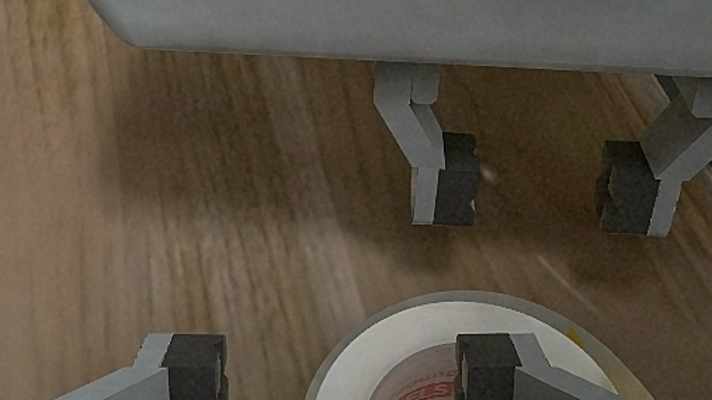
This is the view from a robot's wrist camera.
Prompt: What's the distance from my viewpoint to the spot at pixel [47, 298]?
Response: 0.238 m.

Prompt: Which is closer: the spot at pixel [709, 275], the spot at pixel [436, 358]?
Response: The spot at pixel [436, 358].

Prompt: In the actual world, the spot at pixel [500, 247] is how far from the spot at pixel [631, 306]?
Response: That's roughly 0.036 m.

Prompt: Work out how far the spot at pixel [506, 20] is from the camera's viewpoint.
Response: Roughly 0.189 m.

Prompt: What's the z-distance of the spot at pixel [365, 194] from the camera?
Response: Around 0.263 m.

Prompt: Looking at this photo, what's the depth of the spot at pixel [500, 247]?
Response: 0.254 m from the camera.

